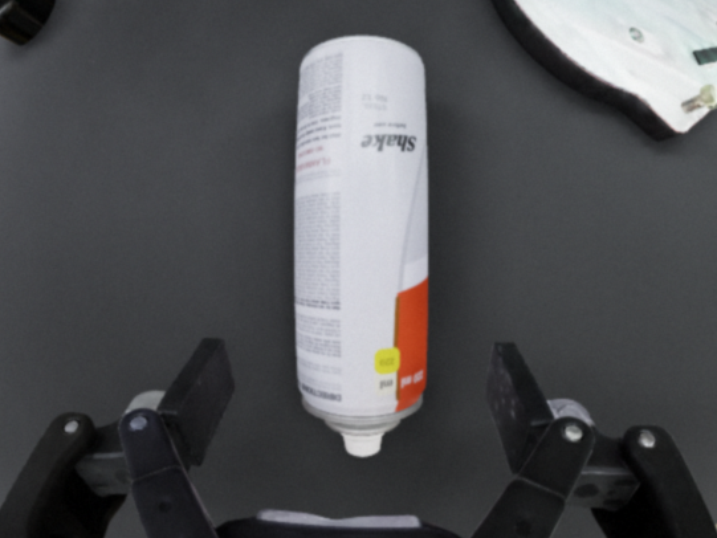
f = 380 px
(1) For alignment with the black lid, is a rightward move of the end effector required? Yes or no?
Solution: No.
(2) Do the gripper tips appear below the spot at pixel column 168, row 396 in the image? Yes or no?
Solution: No.
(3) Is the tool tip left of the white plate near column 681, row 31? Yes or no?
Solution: Yes.
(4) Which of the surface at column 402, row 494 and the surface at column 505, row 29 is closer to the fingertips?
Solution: The surface at column 402, row 494.
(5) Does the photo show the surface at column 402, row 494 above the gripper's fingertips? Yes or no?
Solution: No.
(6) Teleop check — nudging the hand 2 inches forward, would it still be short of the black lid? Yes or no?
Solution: Yes.
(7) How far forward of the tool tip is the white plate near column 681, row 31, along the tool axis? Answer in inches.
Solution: 3.4 inches.
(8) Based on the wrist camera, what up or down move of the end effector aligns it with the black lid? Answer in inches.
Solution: 7.3 inches up.
